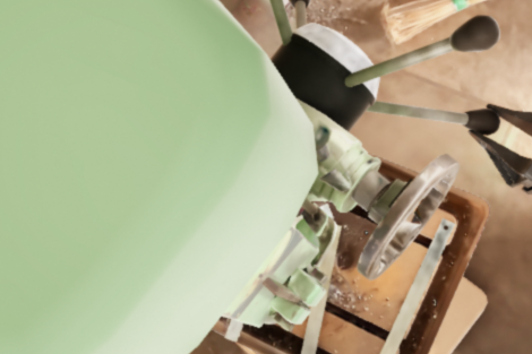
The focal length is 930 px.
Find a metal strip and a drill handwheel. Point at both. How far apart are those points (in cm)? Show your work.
Metal strip: at (425, 267), depth ≈ 131.5 cm
Drill handwheel: at (393, 229), depth ≈ 79.0 cm
Gap in the image plane ≈ 13.2 cm
Depth gap = 131.5 − 79.0 = 52.5 cm
Straight-line distance = √(gap in the image plane² + depth gap²) = √(13.2² + 52.5²) = 54.1 cm
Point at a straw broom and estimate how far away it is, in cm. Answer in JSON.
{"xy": [417, 19], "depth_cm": 220.3}
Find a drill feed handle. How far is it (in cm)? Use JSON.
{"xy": [340, 94], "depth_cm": 90.0}
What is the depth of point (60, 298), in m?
0.442
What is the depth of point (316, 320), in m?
1.311
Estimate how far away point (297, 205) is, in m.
0.608
